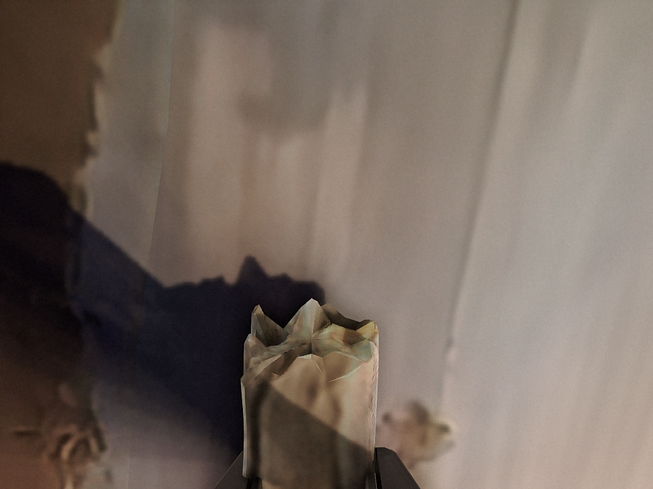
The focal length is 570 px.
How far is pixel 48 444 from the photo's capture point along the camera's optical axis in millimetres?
104

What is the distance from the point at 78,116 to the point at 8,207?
20 millimetres

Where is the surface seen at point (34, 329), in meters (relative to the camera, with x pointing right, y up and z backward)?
(-0.051, -0.015, -0.098)

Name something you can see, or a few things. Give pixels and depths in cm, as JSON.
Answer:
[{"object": "rough wood offcut", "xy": [314, 441], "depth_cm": 8.0}]

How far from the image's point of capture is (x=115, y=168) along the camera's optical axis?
9.1cm

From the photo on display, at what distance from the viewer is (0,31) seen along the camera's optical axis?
87 millimetres

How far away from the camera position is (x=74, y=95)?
0.089 meters

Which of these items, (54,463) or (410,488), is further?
(54,463)

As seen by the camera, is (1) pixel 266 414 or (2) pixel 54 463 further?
(2) pixel 54 463

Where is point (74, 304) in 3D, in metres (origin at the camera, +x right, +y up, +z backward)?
(-0.043, -0.010, -0.097)

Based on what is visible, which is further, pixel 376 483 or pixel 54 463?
pixel 54 463

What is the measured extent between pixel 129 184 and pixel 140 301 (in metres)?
0.020

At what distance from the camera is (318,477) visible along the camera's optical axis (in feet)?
0.269

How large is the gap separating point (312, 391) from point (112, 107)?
0.175ft

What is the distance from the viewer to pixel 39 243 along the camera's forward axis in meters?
0.095

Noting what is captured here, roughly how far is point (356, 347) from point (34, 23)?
0.226 feet

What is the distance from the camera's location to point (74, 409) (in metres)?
0.102

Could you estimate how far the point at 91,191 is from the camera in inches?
3.63
